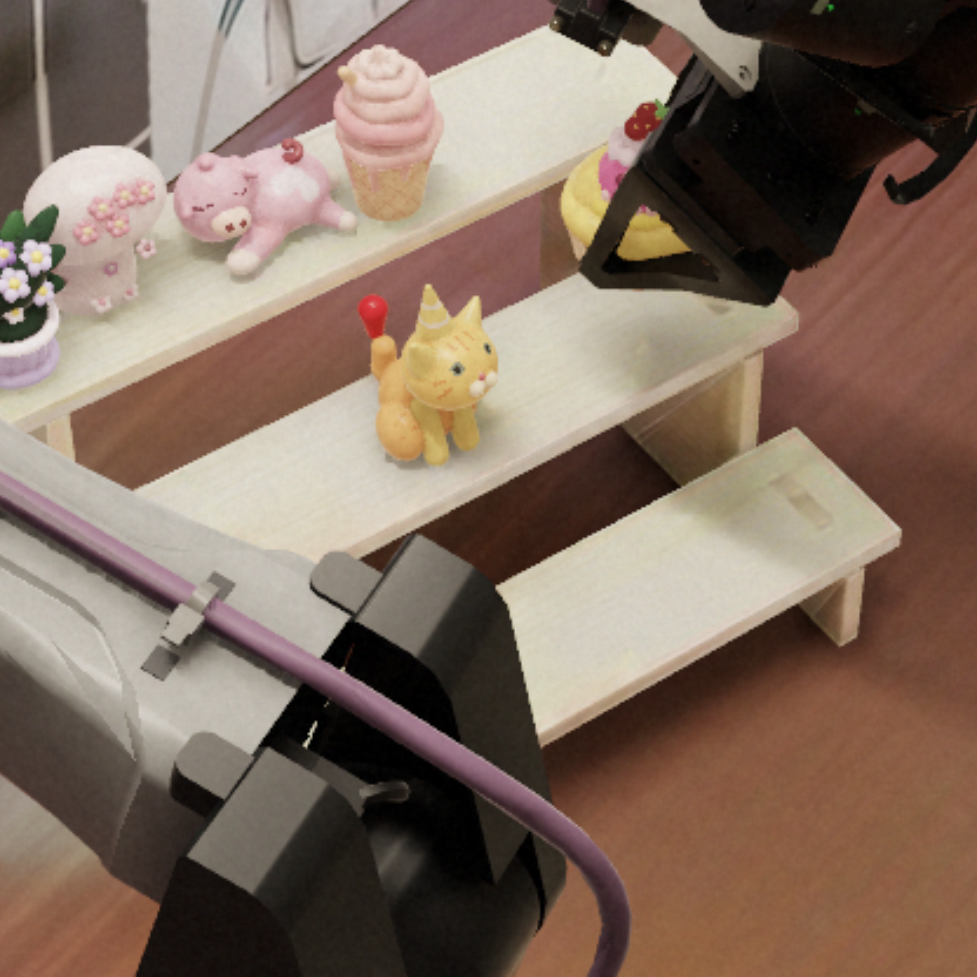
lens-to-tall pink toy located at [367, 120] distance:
1.2 m
